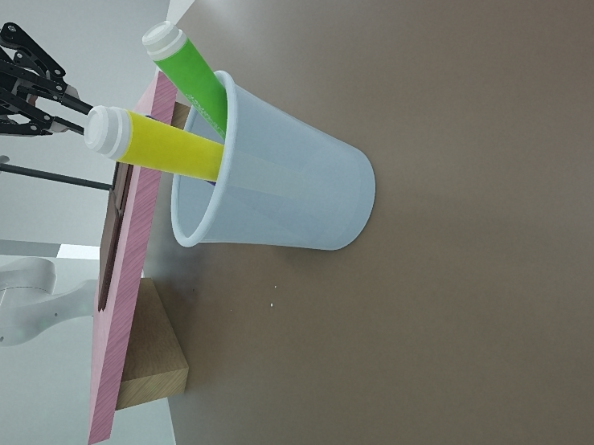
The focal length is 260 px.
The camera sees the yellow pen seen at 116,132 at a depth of 0.088 meters.
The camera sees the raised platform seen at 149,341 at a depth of 0.475 meters.
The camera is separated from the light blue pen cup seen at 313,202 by 0.145 meters.
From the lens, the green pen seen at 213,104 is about 0.128 meters away.
